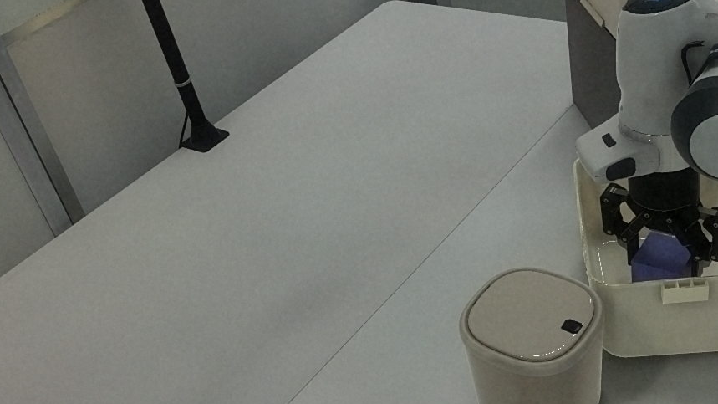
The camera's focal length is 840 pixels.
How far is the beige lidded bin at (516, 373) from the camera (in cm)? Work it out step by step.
Real size ≈ 13.8 cm
Edges: (465, 354), (601, 362)
Size in the image = √((601 − 465)² + (362 − 354)²) = 136 px
Distance = focal length × real size / size in the image = 840 × 13.8 / 136 = 85.2 cm
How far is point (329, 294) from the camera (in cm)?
113.0
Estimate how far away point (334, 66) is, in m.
1.656
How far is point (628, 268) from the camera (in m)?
1.058
